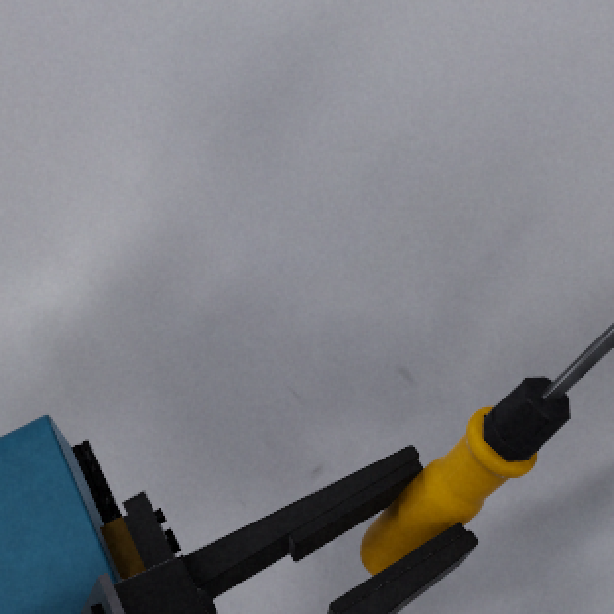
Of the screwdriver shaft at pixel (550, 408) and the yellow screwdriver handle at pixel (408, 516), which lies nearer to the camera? the screwdriver shaft
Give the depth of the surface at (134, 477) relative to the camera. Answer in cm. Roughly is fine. 48 cm
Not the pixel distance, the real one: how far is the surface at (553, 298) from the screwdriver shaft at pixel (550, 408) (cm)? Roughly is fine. 8 cm
